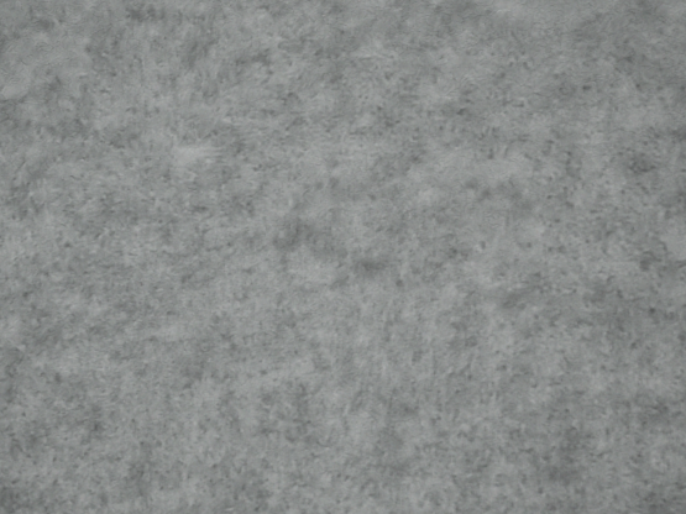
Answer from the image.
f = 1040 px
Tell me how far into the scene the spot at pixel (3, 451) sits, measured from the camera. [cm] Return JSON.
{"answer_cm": 40.3}
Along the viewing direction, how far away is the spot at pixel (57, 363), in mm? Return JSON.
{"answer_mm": 407}
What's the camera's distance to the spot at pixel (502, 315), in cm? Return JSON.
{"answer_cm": 38.0}
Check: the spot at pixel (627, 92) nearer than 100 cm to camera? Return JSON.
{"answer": true}
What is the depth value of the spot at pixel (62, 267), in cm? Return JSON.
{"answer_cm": 41.6}
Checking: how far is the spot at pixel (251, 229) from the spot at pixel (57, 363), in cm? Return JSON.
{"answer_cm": 9.2}
